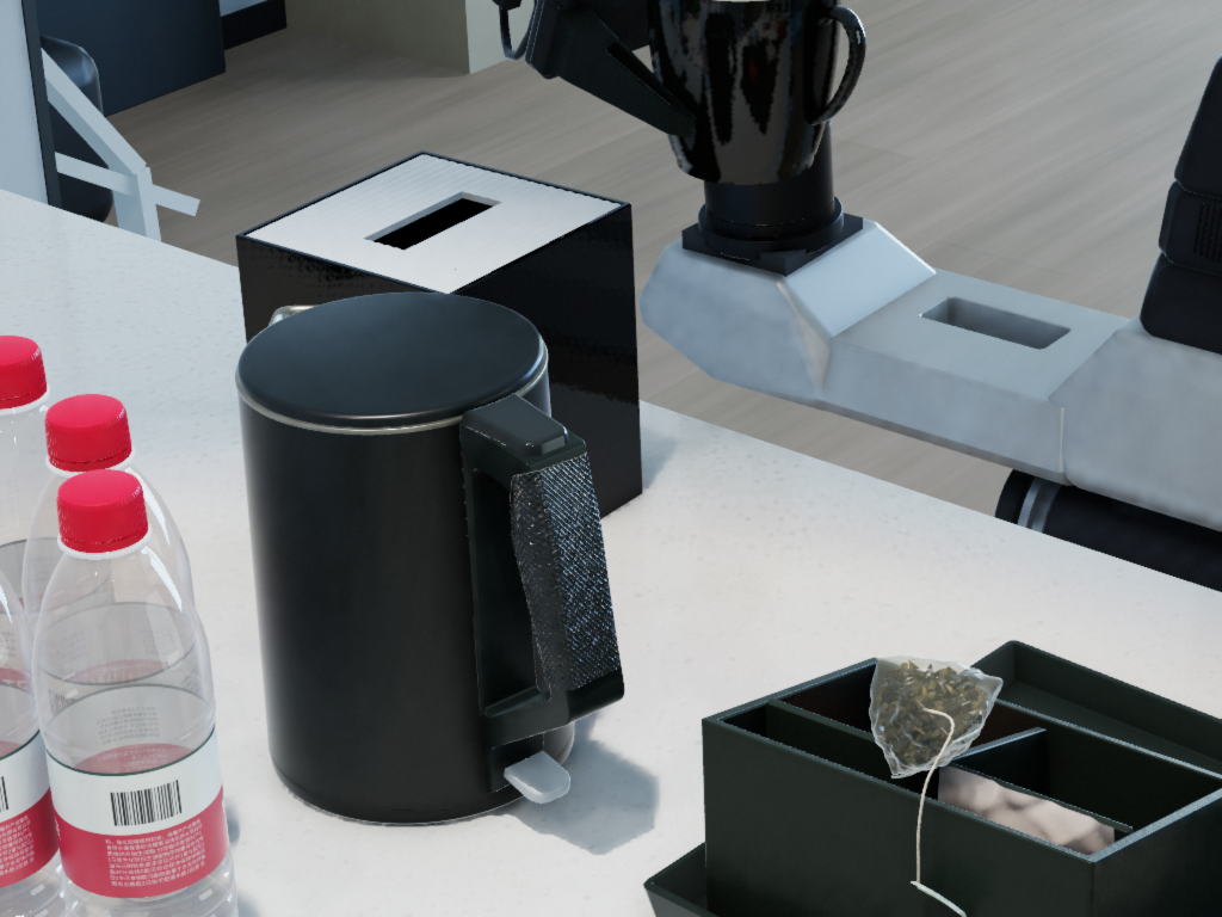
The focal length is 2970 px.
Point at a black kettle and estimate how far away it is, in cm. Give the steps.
Pixel: (479, 666)
Edges: (408, 292), (455, 818)
Size in pixels = sqrt((455 - 408)^2 + (818 - 292)^2) = 528 px
True size ≈ 21.2 cm
Distance = focal length * true size / size in pixels = 2970 * 21.2 / 528 = 119.2 cm
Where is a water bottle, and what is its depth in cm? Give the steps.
Pixel: (160, 765)
Edges: (43, 737), (214, 716)
Size in pixels = sqrt((214 - 43)^2 + (737 - 716)^2) = 172 px
True size ≈ 6.1 cm
Distance = focal length * true size / size in pixels = 2970 * 6.1 / 172 = 105.3 cm
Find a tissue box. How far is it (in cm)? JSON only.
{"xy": [341, 226], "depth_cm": 136.8}
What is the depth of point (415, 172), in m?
1.426
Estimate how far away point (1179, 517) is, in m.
1.660
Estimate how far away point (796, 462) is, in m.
1.470
